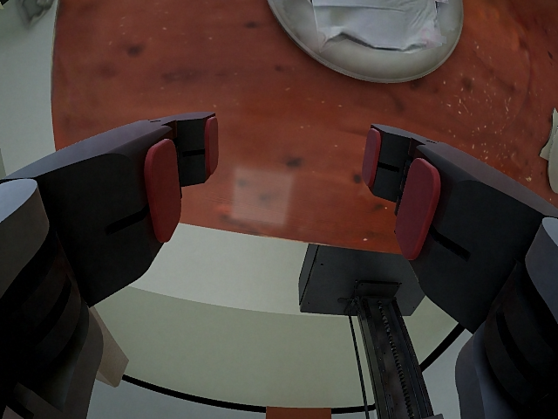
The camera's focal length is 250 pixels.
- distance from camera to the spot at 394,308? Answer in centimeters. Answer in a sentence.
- I'd say 75.6 cm.
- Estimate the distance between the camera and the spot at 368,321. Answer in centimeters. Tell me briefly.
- Approximately 69.9 cm.
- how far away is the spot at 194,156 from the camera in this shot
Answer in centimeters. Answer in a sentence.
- I'd estimate 13.0 cm.
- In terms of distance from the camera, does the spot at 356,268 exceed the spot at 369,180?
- yes
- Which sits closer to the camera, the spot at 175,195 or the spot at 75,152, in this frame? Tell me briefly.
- Looks like the spot at 75,152.
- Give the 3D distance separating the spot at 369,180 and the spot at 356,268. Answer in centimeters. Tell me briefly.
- Best guess: 71.0 cm.
